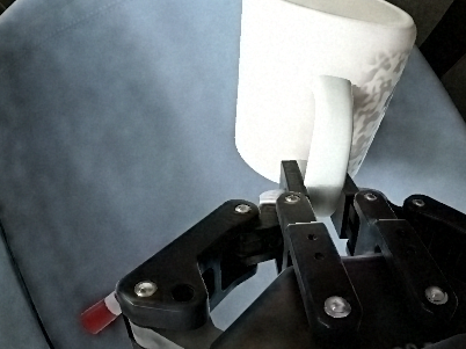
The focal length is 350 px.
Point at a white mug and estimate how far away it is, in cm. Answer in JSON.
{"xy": [299, 87], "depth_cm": 16.1}
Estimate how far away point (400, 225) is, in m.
0.099
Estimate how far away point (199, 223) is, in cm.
10.9
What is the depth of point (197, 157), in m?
0.262
